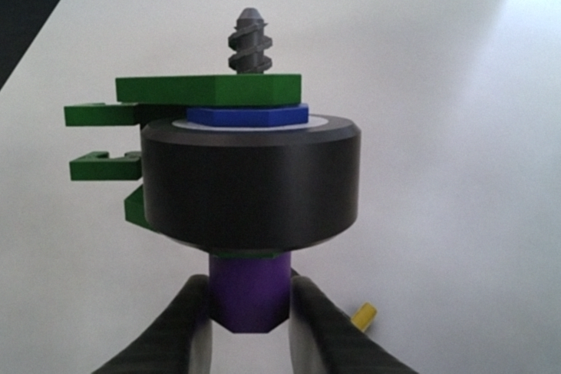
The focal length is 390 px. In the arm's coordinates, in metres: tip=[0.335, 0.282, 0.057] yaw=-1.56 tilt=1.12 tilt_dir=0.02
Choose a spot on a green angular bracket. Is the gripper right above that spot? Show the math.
Green angular bracket: at (134, 108)
Going straight down, the gripper lands: below the picture
Gap right in the picture ≈ -0.036 m
Gap up in the picture ≈ 0.048 m
Picture right, in the arm's axes = (cos(yaw), sin(yaw)) = (cos(-1.56), sin(-1.56)) = (0.011, -1.000)
Picture up, in the arm's axes = (-sin(yaw), cos(yaw)) = (1.000, 0.011)
Move = gap right * picture right + gap up * picture up = -0.036 * (0.011, -1.000) + 0.048 * (1.000, 0.011) = (0.048, 0.037) m
Target = tip + move = (0.335, 0.282) + (0.048, 0.037) = (0.383, 0.319) m
Length of the move = sqrt(0.048^2 + 0.037^2) = 0.061 m
Lined up (within 0.02 m)? 0.061 >= 0.02, so no
